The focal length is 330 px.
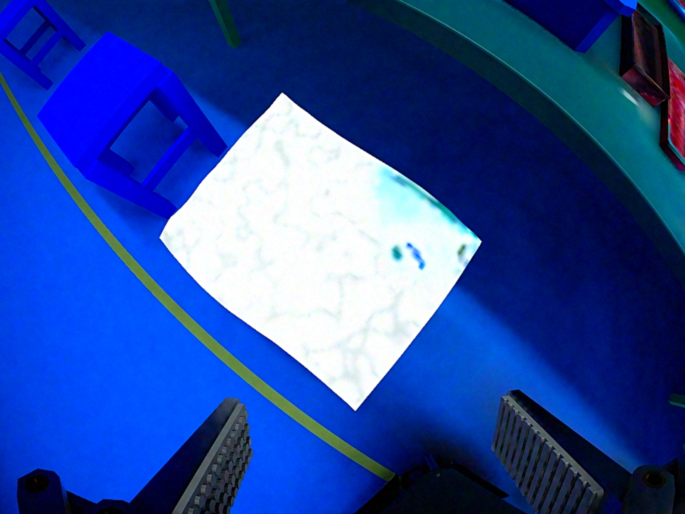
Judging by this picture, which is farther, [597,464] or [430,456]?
[430,456]

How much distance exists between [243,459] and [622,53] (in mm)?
521

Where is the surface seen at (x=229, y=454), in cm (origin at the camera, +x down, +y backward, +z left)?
(5.4, -7.6, 3.1)

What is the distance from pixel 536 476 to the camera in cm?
6.5

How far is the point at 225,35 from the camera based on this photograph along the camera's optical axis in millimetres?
1077

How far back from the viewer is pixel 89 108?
1.932ft

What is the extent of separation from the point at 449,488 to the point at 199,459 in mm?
910

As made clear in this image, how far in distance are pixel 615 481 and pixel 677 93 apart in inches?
20.20

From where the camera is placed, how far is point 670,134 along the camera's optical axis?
0.23 meters

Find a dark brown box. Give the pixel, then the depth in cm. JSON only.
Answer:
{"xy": [637, 57], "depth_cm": 24.0}

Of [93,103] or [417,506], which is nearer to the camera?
[93,103]

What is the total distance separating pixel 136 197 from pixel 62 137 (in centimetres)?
29.2

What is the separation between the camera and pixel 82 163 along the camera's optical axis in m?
0.59

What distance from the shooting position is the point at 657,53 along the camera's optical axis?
0.24m

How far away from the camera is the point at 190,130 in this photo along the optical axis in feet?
2.88

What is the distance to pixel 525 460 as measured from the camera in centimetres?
7.3

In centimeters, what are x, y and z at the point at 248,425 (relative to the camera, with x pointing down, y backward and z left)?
(5.4, -9.4, 3.0)

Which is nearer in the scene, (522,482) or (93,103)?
(522,482)
